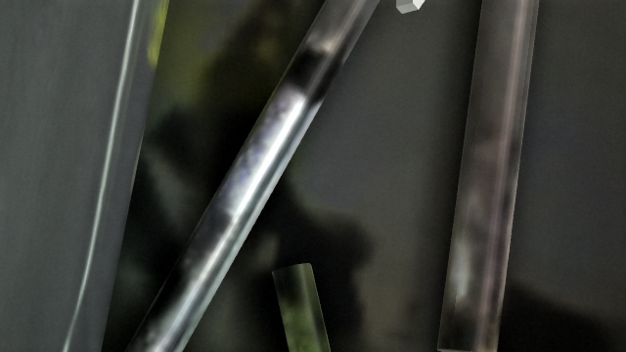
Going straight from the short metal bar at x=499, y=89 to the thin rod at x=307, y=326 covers 0.07 m.
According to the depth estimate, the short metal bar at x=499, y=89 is 0.30 m from the camera.
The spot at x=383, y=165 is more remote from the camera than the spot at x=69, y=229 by 0.07 m.
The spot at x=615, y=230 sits 0.31 m from the camera.
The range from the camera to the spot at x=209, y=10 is 0.32 m.
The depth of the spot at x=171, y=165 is 0.31 m.
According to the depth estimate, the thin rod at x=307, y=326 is 0.30 m from the camera.
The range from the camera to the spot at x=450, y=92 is 0.32 m.
